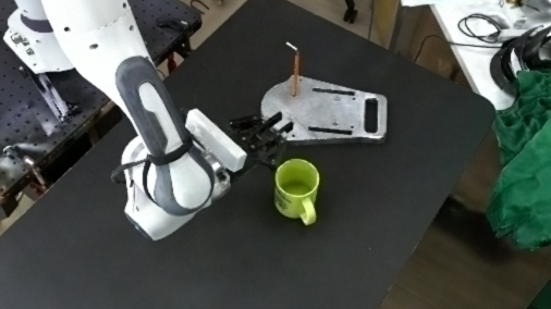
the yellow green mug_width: 7.9 cm
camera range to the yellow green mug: 106.8 cm
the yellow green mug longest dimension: 12.0 cm
